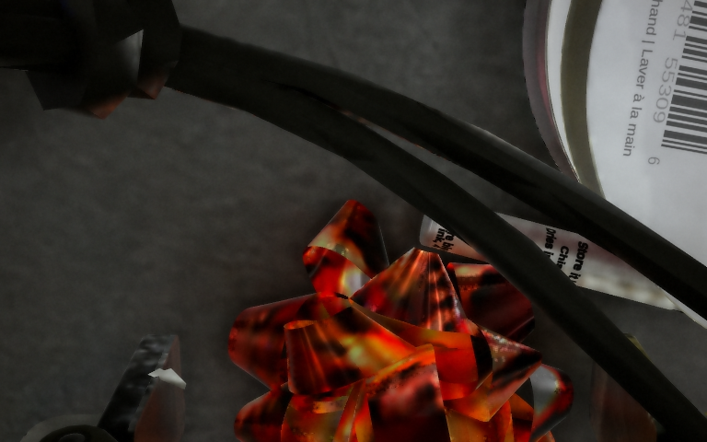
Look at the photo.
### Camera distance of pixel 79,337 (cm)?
roughly 19.5 cm

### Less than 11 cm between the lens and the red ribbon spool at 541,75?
no

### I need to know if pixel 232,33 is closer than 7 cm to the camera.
no

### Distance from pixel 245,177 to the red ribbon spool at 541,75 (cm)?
roughly 6.7 cm

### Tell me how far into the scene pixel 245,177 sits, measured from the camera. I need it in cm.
roughly 18.5 cm

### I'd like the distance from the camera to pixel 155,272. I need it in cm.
roughly 19.1 cm

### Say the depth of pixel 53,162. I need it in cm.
roughly 18.4 cm

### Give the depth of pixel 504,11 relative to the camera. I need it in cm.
roughly 17.4 cm

